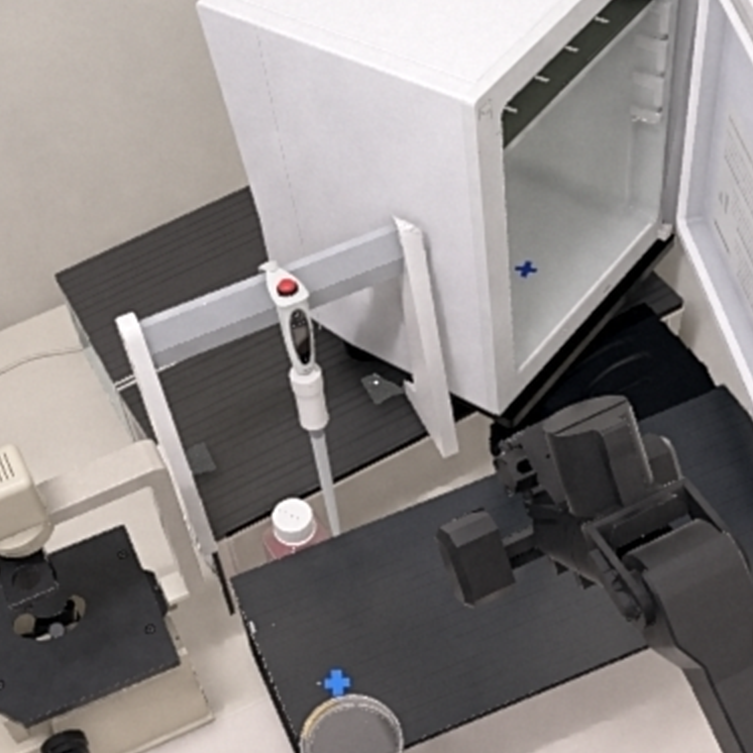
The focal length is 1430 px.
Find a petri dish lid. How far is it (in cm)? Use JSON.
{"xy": [344, 741], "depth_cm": 129.2}
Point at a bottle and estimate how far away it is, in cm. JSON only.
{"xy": [289, 527], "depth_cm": 141.7}
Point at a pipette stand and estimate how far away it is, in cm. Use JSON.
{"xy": [402, 241], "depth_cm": 129.8}
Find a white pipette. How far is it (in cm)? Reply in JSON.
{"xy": [307, 368], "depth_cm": 130.4}
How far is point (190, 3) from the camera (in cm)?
158.8
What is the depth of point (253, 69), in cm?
129.4
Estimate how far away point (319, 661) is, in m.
1.358
